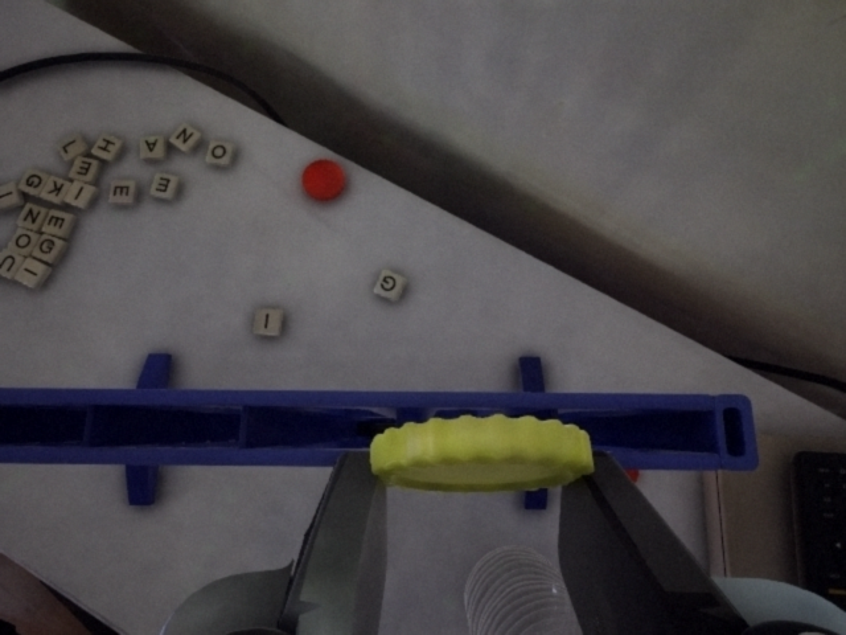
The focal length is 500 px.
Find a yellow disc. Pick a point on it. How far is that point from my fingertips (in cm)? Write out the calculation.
Where the fingertips would meet: at (474, 498), depth: about 8.3 cm
Yellow disc: at (513, 454), depth: about 6.1 cm
Ahead = object depth - fingertip depth = 6.1 - 8.3 = -2.2 cm
Right of the fingertips: about 0.2 cm
Down from the fingertips: about -1.3 cm
Total distance = sqrt(ahead^2 + right^2 + down^2) = sqrt((-2.2)^2 + 0.2^2 + (-1.3)^2) = 2.6 cm
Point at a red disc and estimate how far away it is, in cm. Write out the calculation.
Location: (320, 185)
Edge pixels: (301, 179), (345, 179)
Size in pixels = 345 - 301 = 44 px
Physical size: about 3.3 cm
Depth = focal length * physical size / size in pixels = 500 * 3.3 / 44 = 37.5 cm
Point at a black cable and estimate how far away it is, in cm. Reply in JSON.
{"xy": [3, 74], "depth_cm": 40.3}
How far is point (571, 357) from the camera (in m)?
0.361
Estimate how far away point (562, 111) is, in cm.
30.0
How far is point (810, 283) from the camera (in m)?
0.307
